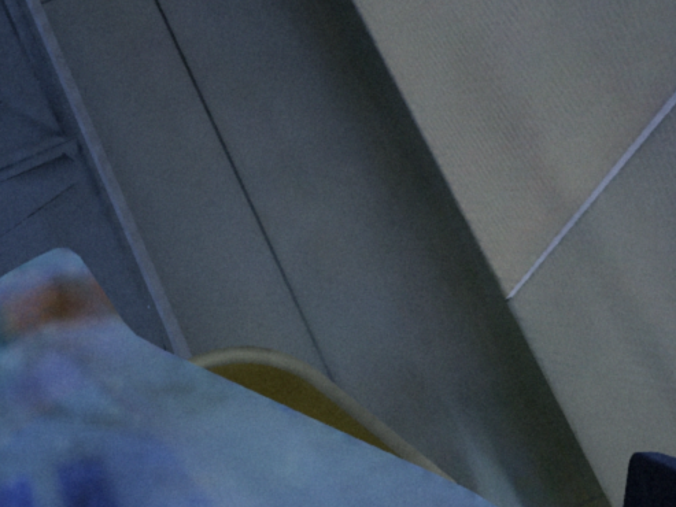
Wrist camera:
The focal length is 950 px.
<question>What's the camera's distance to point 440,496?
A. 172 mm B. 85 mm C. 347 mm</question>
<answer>B</answer>
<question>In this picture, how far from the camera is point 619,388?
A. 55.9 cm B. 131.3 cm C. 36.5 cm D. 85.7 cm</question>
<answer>A</answer>
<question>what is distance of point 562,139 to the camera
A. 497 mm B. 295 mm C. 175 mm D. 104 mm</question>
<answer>A</answer>
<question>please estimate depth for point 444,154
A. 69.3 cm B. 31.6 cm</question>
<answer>A</answer>
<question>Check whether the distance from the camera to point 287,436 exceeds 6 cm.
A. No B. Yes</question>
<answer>B</answer>
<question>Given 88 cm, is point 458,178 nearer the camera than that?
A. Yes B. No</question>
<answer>A</answer>
